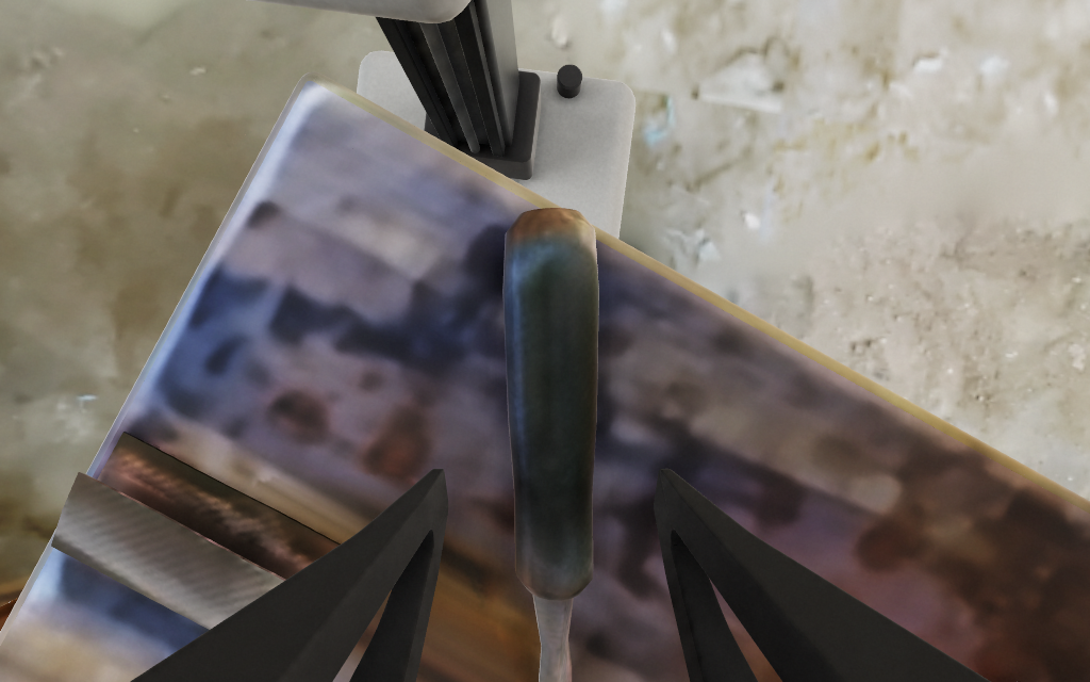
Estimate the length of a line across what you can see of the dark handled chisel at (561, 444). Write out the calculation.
Physical span: about 2.4 cm
Opposite edges: (510, 444), (595, 444)
Span in pixels = 595 - 510 = 85 px
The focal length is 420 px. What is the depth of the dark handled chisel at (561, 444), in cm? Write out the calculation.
Depth = focal length * physical span / span in pixels = 420 * 2.4 / 85 = 11.9 cm
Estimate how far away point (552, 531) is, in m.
0.116
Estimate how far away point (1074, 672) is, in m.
0.139
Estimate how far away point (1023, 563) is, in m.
0.138
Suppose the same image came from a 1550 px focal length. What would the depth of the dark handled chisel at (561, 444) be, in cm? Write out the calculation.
Depth = focal length * physical span / span in pixels = 1550 * 2.4 / 85 = 43.8 cm
